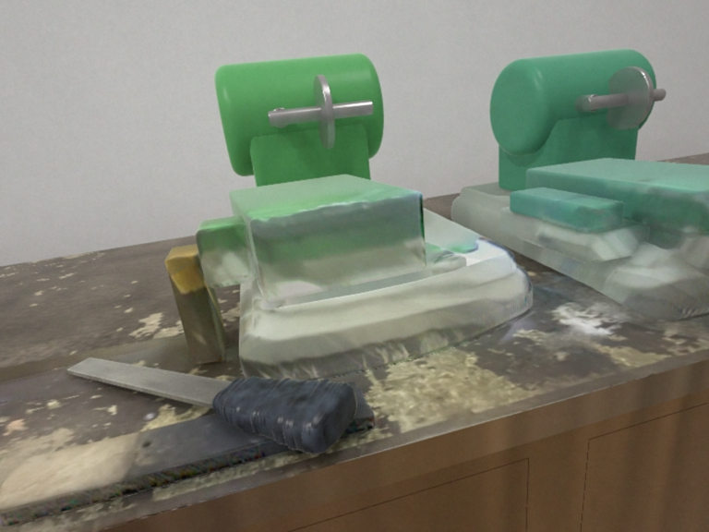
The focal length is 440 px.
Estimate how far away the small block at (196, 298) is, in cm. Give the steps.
Actual span: about 8.5 cm
Edges: (182, 245), (213, 361)
Apparent span = sqrt((213 - 182)^2 + (361 - 245)^2) = 120 px
Distance = focal length * actual span / apparent span = 440 * 8.5 / 120 = 31.2 cm
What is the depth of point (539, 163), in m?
0.49
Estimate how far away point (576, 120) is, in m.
0.46
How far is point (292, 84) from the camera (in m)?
0.39
